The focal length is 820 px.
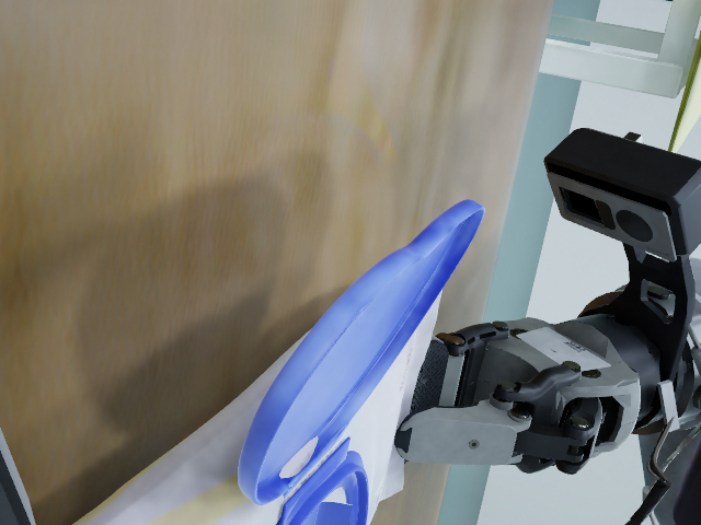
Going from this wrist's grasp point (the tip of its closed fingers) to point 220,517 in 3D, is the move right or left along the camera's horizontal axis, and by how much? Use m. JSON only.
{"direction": "left", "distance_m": 0.031}

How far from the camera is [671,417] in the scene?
0.391 m

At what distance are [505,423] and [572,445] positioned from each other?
32 mm

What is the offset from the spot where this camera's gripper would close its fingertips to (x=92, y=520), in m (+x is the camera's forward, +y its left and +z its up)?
(0.038, 0.055, -0.043)

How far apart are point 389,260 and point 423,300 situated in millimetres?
80

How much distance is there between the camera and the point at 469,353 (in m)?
0.372

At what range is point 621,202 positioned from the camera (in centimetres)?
32.9

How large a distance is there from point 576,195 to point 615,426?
10.7cm

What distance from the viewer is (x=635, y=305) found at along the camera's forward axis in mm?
402

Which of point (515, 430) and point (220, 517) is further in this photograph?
point (515, 430)

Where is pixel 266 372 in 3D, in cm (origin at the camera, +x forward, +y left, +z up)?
(23.5, 2.4, -3.1)

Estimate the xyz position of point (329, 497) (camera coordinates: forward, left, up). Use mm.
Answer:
(242, 6, -69)

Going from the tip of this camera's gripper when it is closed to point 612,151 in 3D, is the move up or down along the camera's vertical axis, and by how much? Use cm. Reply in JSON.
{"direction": "up", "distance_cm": 5.6}

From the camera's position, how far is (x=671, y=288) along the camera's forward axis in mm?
380

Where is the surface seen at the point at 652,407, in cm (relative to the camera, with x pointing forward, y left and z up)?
(40.0, -14.7, -7.1)

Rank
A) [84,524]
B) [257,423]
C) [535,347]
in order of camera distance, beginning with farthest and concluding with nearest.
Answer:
[535,347]
[84,524]
[257,423]

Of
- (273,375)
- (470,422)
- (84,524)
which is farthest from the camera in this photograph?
(470,422)

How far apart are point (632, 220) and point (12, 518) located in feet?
0.901

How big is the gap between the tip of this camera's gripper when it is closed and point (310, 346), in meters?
0.018

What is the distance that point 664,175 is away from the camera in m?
0.319

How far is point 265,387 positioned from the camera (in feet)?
0.729

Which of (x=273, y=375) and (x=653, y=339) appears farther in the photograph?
(x=653, y=339)

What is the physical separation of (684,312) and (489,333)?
9.0 cm

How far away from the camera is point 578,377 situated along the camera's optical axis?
0.353 m

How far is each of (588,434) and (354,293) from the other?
214 mm

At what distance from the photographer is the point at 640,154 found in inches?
13.09

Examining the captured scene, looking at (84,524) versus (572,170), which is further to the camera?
(572,170)
